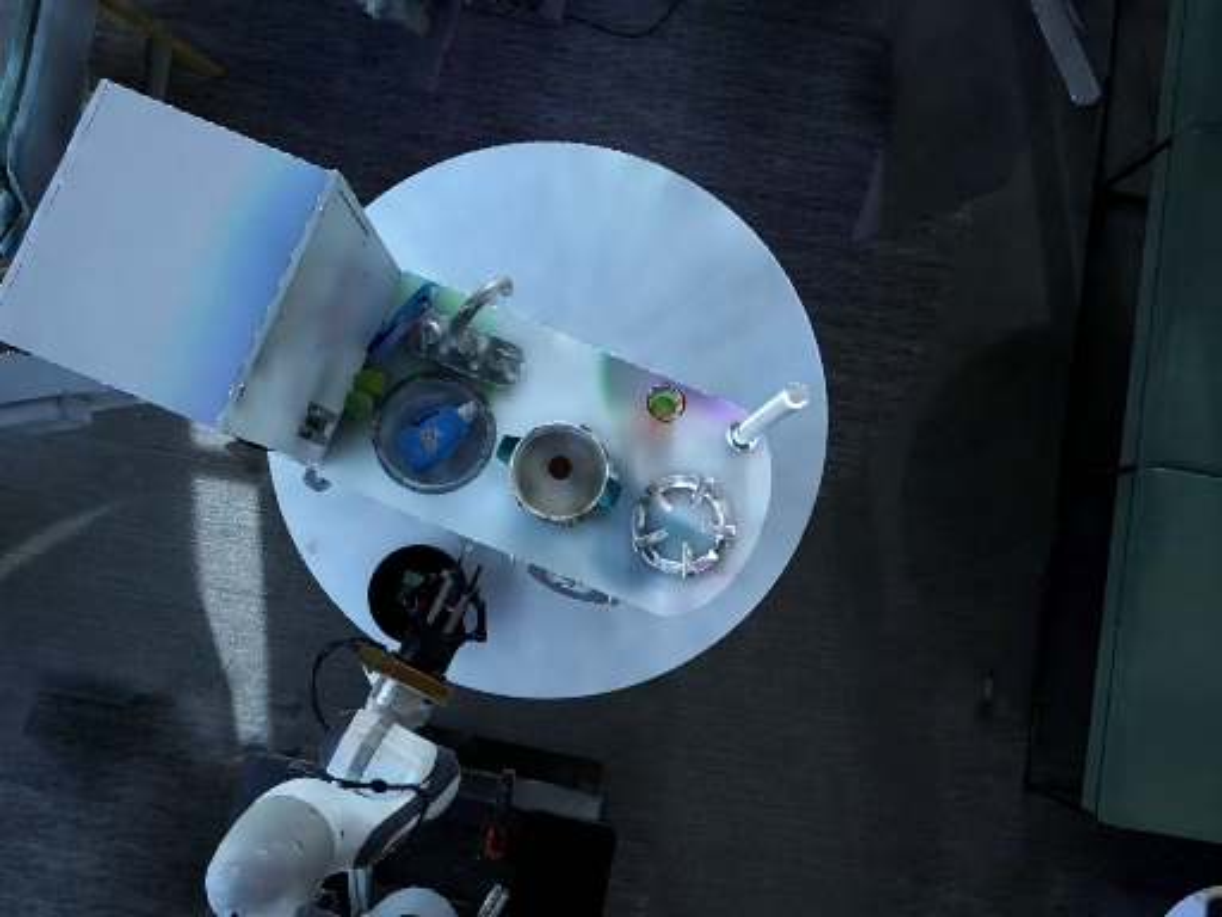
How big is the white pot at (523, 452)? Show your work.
Real size ≈ 13.3 cm
Edges: (510, 485), (605, 457)
Size in the image = √((605 - 510)² + (485 - 457)²) = 99 px
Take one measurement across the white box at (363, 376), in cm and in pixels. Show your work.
Real size ≈ 91.6 cm
Edges: (21, 241), (758, 533)
Size in the image = √((758 - 21)² + (533 - 241)²) = 793 px
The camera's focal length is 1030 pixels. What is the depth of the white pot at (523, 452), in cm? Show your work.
Distance from the camera = focal length × real size / size in the image = 1030 × 13.3 / 99 = 138.4 cm
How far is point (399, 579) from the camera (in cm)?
180.3
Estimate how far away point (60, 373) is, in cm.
121.6
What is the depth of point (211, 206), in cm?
101.8
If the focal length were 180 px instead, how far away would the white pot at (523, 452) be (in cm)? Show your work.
Distance from the camera = focal length × real size / size in the image = 180 × 13.3 / 99 = 24.2 cm
